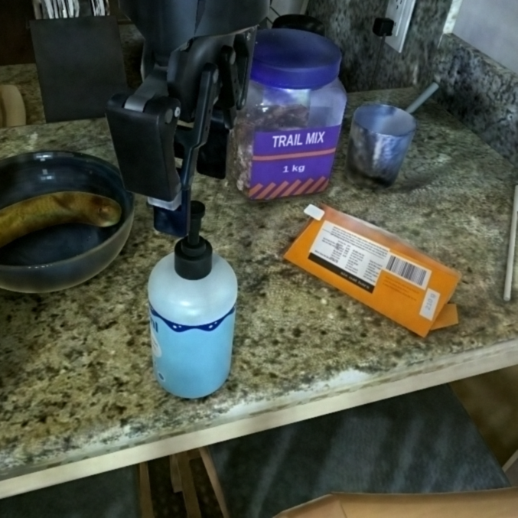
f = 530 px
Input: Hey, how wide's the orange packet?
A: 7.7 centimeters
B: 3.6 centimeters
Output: A
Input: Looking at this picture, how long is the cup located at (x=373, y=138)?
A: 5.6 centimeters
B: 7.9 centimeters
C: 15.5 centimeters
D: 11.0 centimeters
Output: D
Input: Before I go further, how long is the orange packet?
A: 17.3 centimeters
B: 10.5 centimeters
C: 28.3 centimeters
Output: A
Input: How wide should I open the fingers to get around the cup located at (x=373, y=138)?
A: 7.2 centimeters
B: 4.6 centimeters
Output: A
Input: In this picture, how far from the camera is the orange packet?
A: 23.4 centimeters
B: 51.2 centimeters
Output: B
